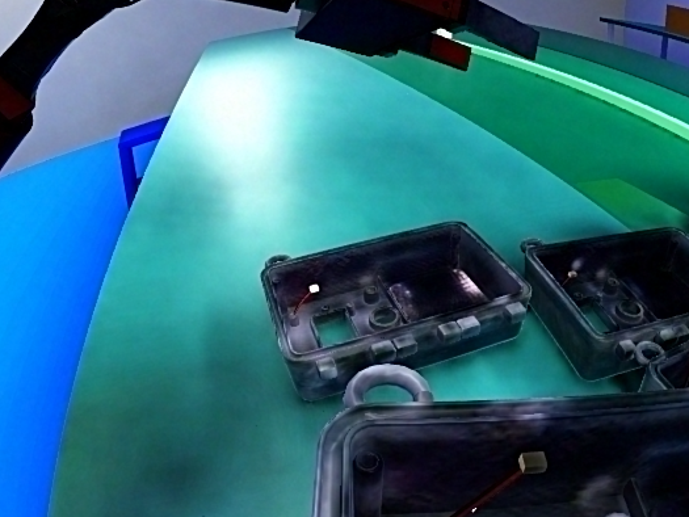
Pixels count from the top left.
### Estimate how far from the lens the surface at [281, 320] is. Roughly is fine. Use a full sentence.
Judging by eye, the surface at [281, 320] is 10 inches from the camera.

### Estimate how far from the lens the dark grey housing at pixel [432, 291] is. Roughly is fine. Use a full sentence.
Judging by eye, the dark grey housing at pixel [432, 291] is 12 inches from the camera.

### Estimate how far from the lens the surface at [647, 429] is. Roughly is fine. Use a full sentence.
Judging by eye, the surface at [647, 429] is 3 inches from the camera.

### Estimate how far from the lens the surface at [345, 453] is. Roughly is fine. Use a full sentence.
Judging by eye, the surface at [345, 453] is 3 inches from the camera.

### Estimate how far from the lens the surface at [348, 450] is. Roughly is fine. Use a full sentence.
Judging by eye, the surface at [348, 450] is 3 inches from the camera.

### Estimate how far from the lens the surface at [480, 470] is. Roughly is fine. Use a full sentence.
Judging by eye, the surface at [480, 470] is 3 inches from the camera.

